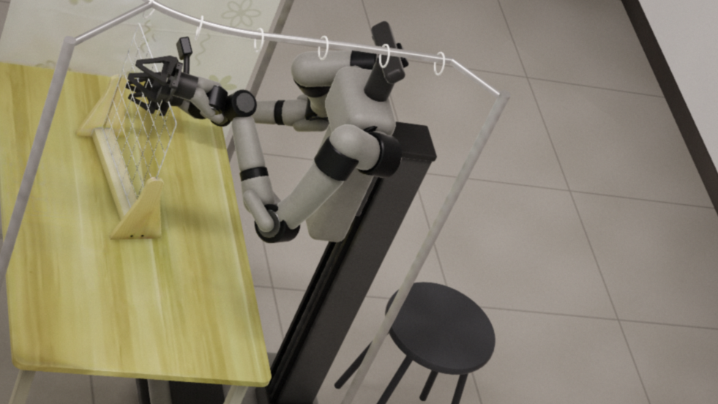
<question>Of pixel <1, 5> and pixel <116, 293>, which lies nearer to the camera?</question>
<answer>pixel <116, 293></answer>
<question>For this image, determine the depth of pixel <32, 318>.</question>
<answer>4.11 m</answer>
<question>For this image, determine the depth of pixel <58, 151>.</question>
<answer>4.53 m</answer>
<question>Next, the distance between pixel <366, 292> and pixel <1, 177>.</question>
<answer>0.94 m</answer>
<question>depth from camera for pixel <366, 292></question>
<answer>4.53 m</answer>
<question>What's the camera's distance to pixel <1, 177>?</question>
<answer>4.39 m</answer>
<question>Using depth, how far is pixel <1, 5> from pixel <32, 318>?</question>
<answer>2.19 m</answer>
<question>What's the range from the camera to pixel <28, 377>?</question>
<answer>4.09 m</answer>
